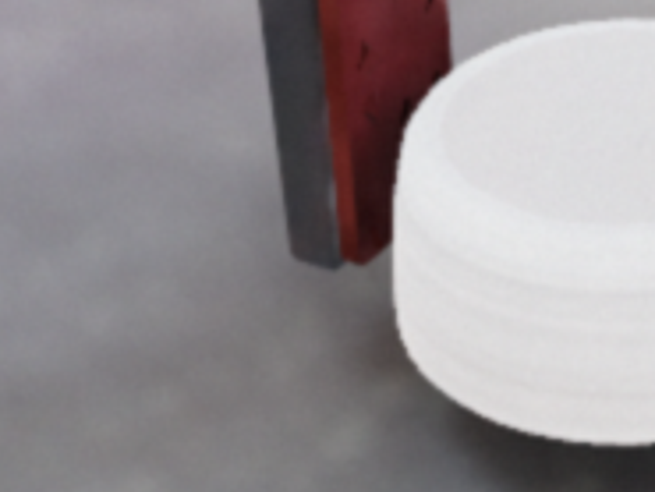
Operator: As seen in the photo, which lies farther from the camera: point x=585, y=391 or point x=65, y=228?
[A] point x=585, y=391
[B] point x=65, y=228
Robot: B
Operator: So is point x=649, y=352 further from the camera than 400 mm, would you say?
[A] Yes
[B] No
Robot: B
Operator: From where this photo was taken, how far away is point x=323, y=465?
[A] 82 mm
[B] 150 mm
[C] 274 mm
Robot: C
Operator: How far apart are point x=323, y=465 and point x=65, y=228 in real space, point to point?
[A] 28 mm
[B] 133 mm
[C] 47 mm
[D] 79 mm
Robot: C
